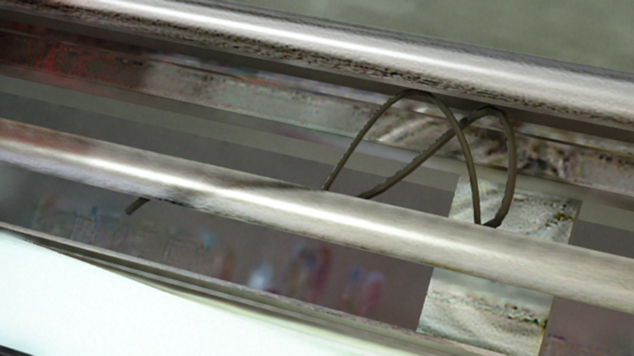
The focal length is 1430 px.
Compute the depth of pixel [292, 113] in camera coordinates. The depth is 69.7 cm.
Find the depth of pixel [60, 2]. It's roughly 69.6 cm from the lens.
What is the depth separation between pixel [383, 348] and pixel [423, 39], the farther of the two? Roughly 10.1 cm.
